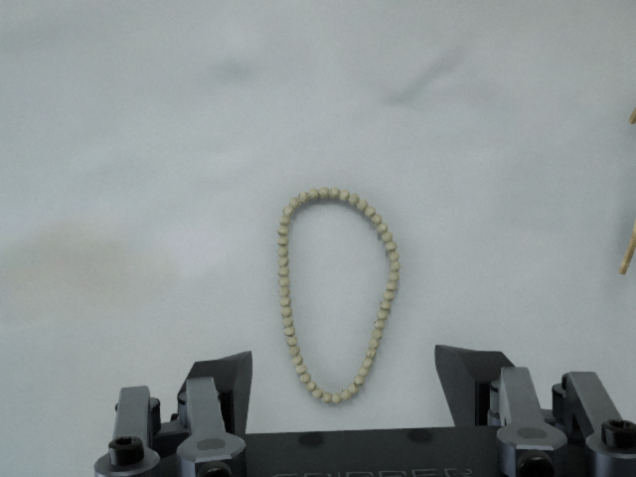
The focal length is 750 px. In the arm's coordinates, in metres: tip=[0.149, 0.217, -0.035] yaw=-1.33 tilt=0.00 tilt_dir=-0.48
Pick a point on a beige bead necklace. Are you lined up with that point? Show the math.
Beige bead necklace: pixel (311, 387)
Going straight down, the gripper lands at: (339, 331)
Error right in the picture ~ -0.011 m
Error up in the picture ~ -0.018 m
Picture right, in the arm's axes = (cos(yaw), sin(yaw)) = (cos(-1.33), sin(-1.33)) = (0.238, -0.971)
Picture up, in the arm's axes = (-sin(yaw), cos(yaw)) = (0.971, 0.238)
Move = error right * picture right + error up * picture up = -0.011 * (0.238, -0.971) + (-0.018) * (0.971, 0.238) = (-0.020, 0.006) m
Goal = tip + move = (0.149, 0.217) + (-0.020, 0.006) = (0.129, 0.223) m
Length of the move = sqrt((-0.020)**2 + 0.006**2) = 0.021 m
Lined up (within 0.02 m)? 0.021 >= 0.02, so no
